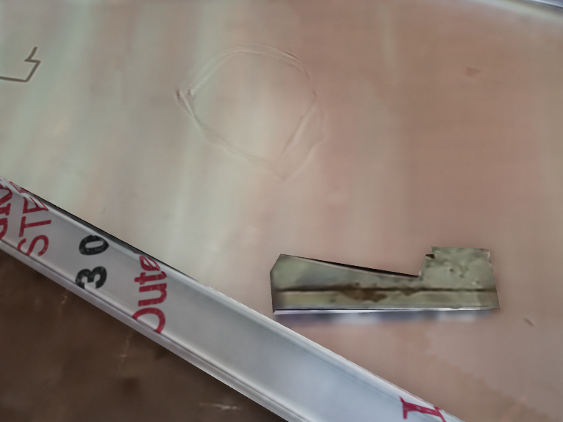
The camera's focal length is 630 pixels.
The z-distance from the camera to pixel (369, 44) is 44.3 cm.
The distance separating pixel (64, 256) and pixel (6, 324) is roughly 6.9 cm.
Looking at pixel (151, 403) and pixel (93, 101), the camera sits closer to pixel (151, 403).
